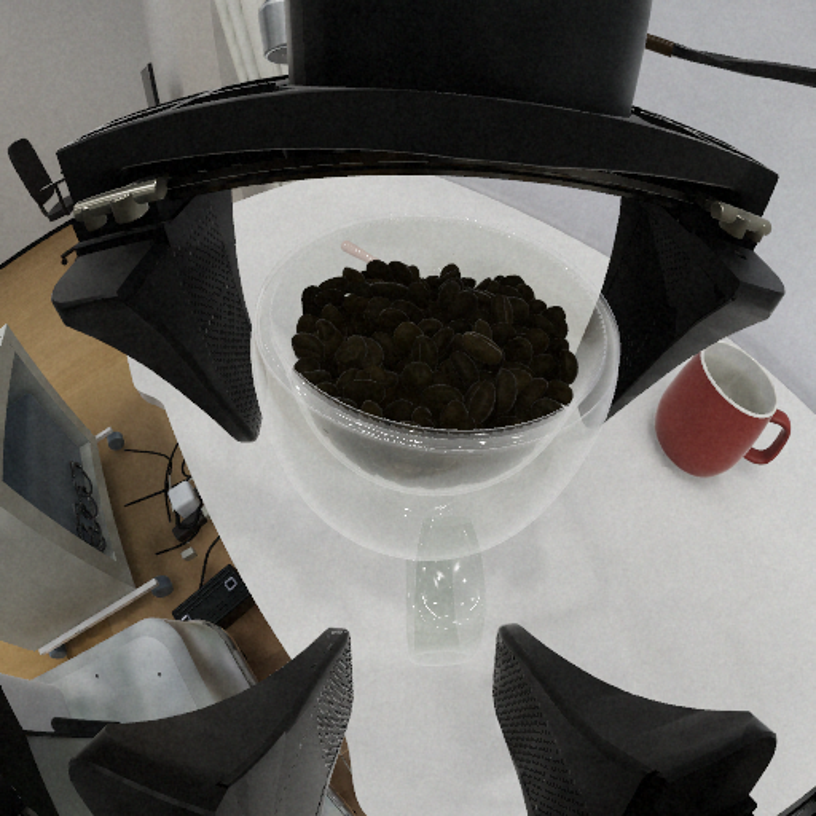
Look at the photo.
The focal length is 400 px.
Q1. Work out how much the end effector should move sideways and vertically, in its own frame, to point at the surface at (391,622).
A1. 14 mm left, 69 mm down.

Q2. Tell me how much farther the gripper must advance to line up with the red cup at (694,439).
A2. ~161 mm.

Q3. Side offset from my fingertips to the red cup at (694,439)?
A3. 215 mm right.

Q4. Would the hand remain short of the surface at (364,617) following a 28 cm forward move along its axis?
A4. No.

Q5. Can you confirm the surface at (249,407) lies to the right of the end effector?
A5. No.

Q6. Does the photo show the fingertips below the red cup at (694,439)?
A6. Yes.

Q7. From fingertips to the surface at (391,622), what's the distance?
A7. ~152 mm.

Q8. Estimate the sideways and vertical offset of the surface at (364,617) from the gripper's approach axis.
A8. 31 mm left, 67 mm down.

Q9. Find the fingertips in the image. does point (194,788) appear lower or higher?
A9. Lower.

